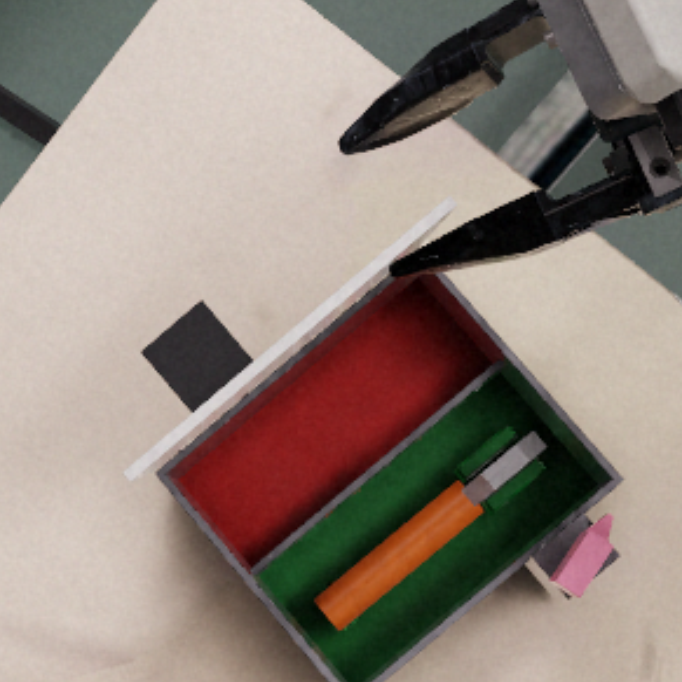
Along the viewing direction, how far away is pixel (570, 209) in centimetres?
50.0 cm
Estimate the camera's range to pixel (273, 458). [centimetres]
63.4 cm
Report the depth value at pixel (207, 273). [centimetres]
65.2 cm
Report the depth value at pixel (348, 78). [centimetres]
66.1 cm
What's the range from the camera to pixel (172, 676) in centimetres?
63.1 cm
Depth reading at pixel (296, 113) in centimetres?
66.0 cm
